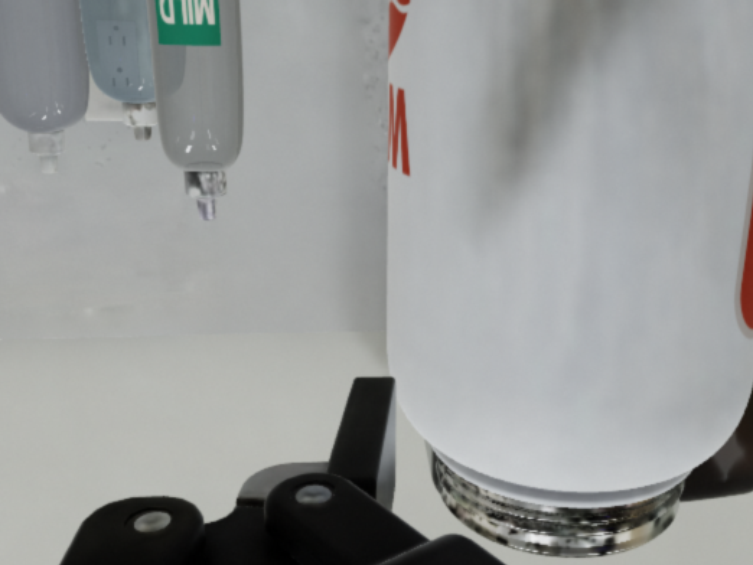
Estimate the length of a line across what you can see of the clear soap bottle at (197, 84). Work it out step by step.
Actual size ≈ 5.6 cm
Opposite edges: (154, 86), (243, 83)
Apparent size = √((243 − 154)² + (86 − 83)²) = 89 px
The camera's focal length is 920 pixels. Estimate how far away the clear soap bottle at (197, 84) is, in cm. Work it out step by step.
Depth = focal length × actual size / apparent size = 920 × 5.6 / 89 = 57.9 cm
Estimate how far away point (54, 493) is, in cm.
98.6
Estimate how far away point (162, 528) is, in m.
0.11
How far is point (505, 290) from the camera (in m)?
0.18
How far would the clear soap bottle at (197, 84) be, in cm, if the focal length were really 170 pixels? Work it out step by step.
Depth = focal length × actual size / apparent size = 170 × 5.6 / 89 = 10.7 cm
